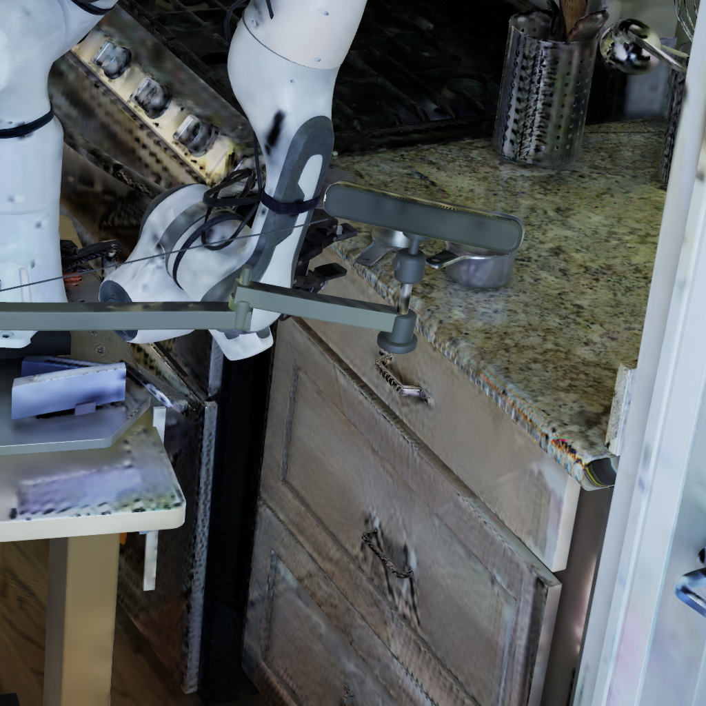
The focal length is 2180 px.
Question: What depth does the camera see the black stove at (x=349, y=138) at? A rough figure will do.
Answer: Roughly 2.9 m.

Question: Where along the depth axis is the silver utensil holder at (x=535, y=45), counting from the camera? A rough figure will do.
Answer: Depth: 2.8 m.

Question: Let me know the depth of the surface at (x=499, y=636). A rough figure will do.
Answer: Around 2.5 m.

